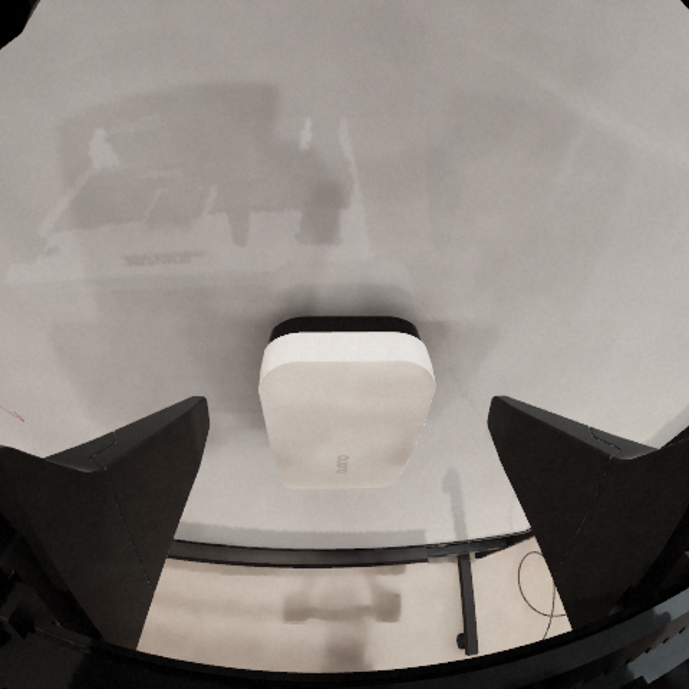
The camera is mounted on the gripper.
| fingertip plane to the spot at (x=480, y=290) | 28 mm. |
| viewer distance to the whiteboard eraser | 119 mm. |
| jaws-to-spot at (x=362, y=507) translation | Right 32 mm, down 204 mm, forward 180 mm. |
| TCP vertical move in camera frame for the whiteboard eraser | Up. |
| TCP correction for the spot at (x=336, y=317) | Left 4 mm, up 22 mm. |
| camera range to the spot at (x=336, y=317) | 132 mm. |
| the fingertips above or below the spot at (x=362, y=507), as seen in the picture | Above. |
